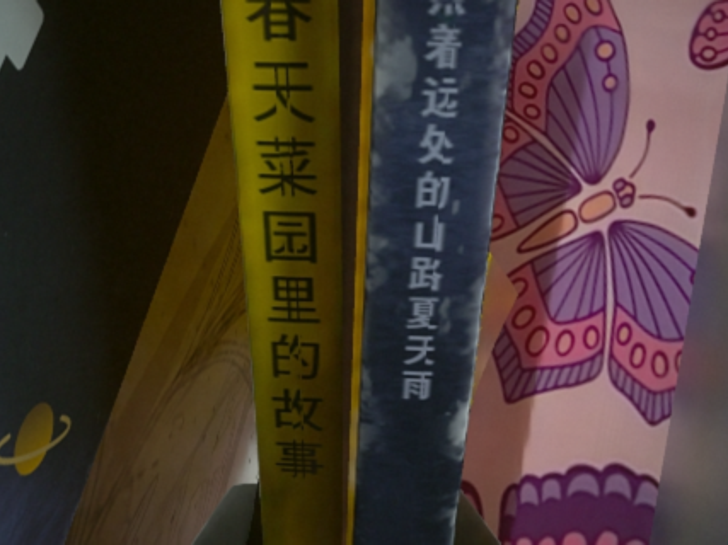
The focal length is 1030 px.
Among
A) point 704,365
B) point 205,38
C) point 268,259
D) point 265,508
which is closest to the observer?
point 268,259

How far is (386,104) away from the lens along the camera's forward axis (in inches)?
3.14

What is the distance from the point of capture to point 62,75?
10.9cm

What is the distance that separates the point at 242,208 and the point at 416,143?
0.022 metres

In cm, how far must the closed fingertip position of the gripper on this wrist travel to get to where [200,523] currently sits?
9.9

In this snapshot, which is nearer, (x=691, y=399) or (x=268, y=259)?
(x=268, y=259)

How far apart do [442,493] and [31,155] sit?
5.4 cm

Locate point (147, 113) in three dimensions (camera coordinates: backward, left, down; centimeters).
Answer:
(-13.1, 2.8, -2.0)

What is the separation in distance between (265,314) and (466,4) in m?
0.041

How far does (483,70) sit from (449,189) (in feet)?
0.034

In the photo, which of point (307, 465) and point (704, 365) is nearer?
point (307, 465)

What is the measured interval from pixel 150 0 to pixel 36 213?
0.033 m

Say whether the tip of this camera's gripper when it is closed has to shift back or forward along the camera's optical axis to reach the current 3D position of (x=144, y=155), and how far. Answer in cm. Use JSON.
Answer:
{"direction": "back", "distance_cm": 1.8}

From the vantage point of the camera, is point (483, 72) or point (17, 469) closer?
point (483, 72)

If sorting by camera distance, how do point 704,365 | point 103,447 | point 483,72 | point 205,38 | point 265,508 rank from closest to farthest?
1. point 483,72
2. point 265,508
3. point 205,38
4. point 103,447
5. point 704,365

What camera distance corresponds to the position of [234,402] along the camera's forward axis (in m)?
0.248

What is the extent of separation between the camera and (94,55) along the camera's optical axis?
0.115 metres

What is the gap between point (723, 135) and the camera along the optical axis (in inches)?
20.57

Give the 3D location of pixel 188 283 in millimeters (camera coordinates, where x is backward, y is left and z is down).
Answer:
(-202, 34, 2)

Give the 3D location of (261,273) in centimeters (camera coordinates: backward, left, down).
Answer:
(-10.0, 1.0, 0.0)

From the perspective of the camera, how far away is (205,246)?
0.680 ft

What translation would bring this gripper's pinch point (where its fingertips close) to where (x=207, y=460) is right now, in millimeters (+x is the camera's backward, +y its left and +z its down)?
(-85, 34, 8)

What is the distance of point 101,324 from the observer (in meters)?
0.131

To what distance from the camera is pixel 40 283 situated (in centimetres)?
11.3

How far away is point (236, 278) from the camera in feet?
0.756

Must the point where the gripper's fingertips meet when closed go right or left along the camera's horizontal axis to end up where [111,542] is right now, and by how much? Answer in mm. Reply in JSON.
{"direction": "left", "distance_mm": 44}
